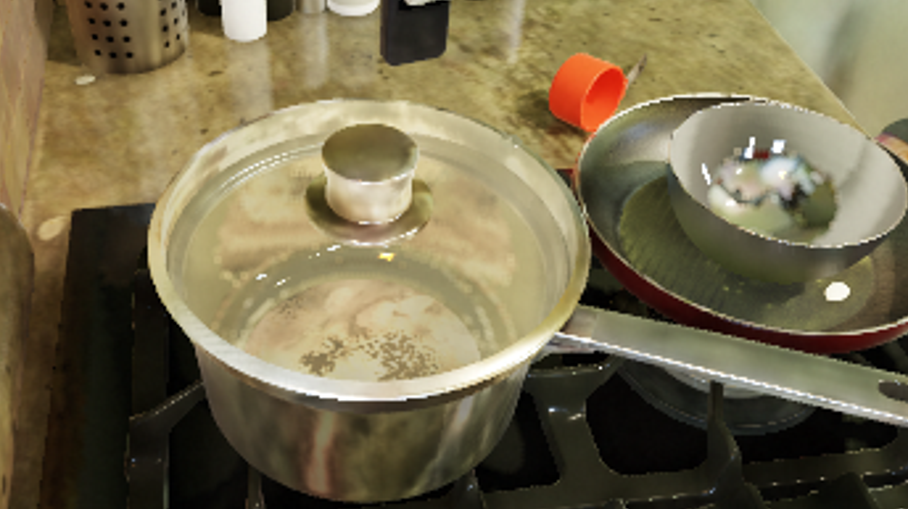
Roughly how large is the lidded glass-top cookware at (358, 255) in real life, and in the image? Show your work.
Real size ≈ 18.7 cm
Opposite edges: (147, 255), (590, 255)
Size in the image = 590 - 147 = 443 px
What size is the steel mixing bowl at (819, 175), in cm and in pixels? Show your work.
Real size ≈ 12.3 cm
Opposite edges: (668, 193), (907, 193)
Size in the image = 907 - 668 = 239 px
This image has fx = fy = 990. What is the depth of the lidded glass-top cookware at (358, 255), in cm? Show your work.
Depth = focal length × real size / size in the image = 990 × 18.7 / 443 = 41.8 cm
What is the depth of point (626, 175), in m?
0.611
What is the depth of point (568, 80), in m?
0.734
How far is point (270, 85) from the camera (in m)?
0.807
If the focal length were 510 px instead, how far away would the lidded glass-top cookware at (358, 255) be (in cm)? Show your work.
Depth = focal length × real size / size in the image = 510 × 18.7 / 443 = 21.5 cm
